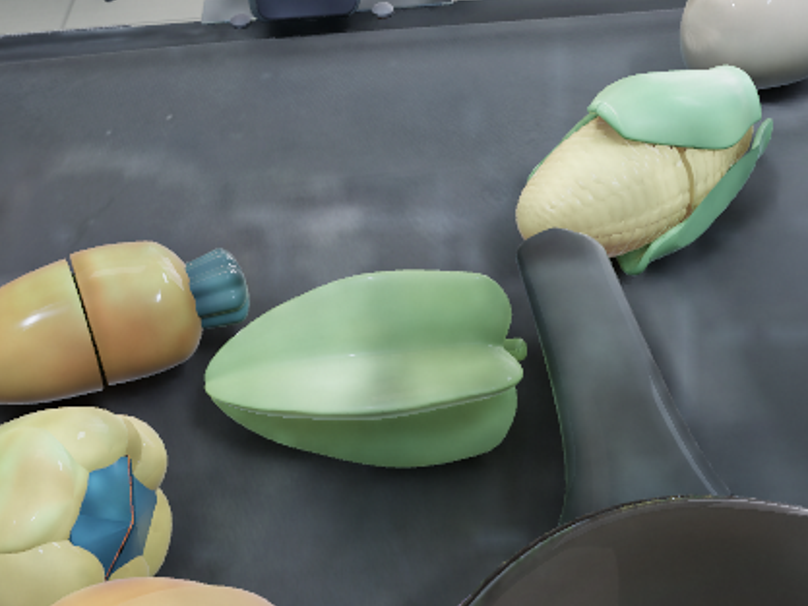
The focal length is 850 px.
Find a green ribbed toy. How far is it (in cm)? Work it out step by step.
Location: (407, 349)
Endpoints: (207, 368), (522, 368)
Apparent size = 522 - 207 = 315 px
True size ≈ 7.5 cm
Distance from the camera = focal length * true size / apparent size = 850 * 7.5 / 315 = 20.2 cm
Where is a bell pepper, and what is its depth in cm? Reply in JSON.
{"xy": [109, 517], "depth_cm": 16.6}
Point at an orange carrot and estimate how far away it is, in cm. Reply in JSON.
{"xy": [146, 310], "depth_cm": 21.4}
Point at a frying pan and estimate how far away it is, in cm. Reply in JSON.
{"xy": [576, 299], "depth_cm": 20.5}
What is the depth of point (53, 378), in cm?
21.6
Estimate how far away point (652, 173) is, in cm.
22.8
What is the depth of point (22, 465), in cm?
16.0
